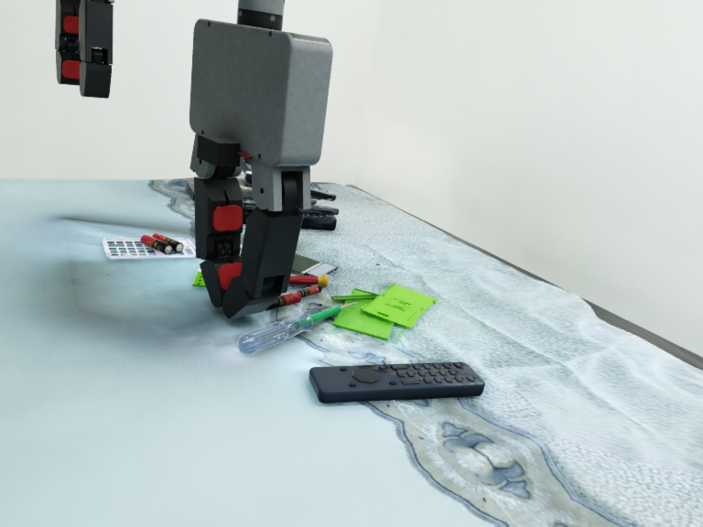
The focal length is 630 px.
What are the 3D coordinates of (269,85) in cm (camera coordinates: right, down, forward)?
(-7.1, -15.5, 55.6)

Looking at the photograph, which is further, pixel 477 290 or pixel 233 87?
pixel 477 290

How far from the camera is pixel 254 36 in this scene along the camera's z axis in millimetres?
565

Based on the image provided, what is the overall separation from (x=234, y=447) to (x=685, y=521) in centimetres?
34.2

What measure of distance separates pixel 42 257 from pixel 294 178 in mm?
372

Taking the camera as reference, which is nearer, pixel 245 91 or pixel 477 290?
pixel 245 91

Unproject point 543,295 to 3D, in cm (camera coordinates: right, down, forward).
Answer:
(27.2, 4.5, 88.5)

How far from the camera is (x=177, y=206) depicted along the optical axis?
3.486 feet

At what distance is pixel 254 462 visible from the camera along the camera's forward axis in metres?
0.466

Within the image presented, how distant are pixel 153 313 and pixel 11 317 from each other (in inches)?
5.07

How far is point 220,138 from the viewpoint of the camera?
613 mm

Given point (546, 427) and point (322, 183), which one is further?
point (322, 183)

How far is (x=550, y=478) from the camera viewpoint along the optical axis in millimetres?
492

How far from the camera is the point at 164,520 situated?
40.2 cm

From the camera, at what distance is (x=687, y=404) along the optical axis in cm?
62.5

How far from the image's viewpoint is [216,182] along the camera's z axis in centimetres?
68.2

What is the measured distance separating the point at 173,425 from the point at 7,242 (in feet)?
1.474
